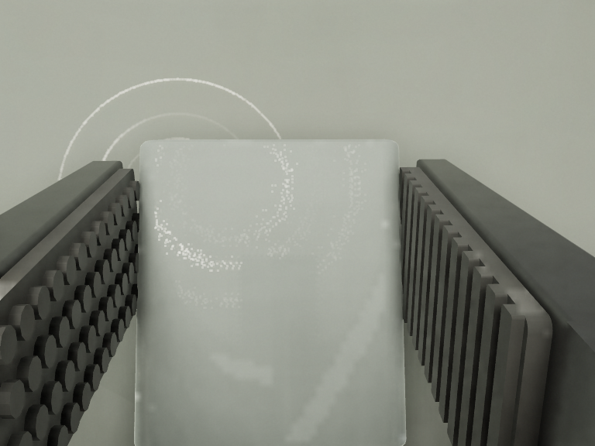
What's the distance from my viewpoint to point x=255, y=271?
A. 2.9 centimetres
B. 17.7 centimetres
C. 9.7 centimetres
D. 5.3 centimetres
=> C
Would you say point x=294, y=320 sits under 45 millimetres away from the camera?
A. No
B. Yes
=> A
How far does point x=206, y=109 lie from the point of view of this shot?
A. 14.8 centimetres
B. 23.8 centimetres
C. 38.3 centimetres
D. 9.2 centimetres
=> A
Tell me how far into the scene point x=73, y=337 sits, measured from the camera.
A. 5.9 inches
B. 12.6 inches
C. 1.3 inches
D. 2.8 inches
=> D
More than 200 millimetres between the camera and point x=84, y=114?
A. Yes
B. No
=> B
